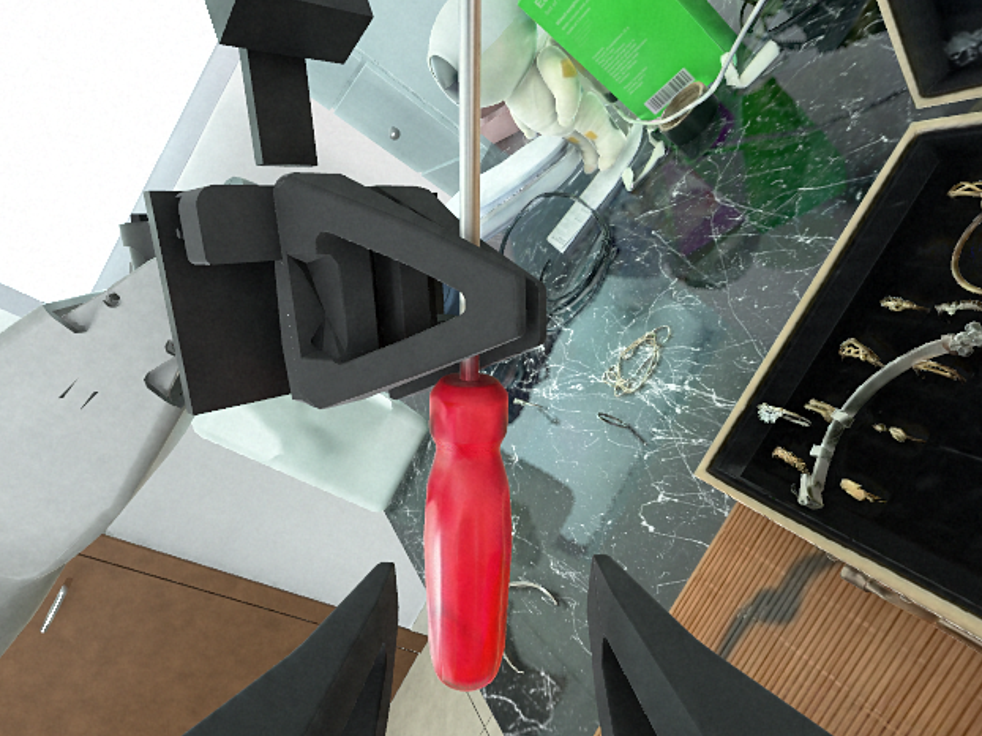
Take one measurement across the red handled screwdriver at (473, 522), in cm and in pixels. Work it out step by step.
Real span: about 2.5 cm
Endpoints: (425, 522), (511, 522)
Span in the image = 511 - 425 = 86 px
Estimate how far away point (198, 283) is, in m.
0.177
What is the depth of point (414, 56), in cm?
97.4
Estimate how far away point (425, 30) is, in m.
0.971
